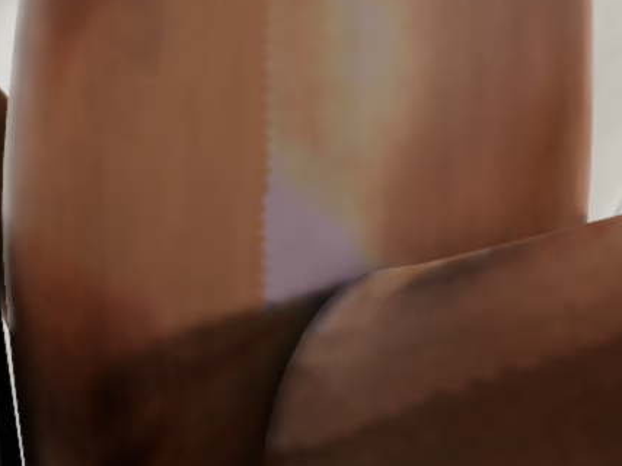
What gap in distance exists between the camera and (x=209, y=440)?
1.77 inches

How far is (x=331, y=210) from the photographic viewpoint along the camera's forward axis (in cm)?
4.1

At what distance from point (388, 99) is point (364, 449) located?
0.78 inches

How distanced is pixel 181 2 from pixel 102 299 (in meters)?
0.019

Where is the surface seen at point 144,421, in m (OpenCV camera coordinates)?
(-0.011, 0.012, 0.046)

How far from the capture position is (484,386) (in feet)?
0.072

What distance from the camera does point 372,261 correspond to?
0.137ft

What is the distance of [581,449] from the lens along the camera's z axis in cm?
1.8

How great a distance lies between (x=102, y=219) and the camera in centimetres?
4.3

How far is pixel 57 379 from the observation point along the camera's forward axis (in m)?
0.049

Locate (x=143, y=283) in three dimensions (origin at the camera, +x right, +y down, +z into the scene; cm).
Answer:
(-1.0, 0.3, 4.3)

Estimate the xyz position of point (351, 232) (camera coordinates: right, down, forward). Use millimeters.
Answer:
(2, 0, 41)

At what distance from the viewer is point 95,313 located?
0.045 m

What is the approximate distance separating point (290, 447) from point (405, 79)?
2.2cm

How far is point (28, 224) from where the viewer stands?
0.048 m
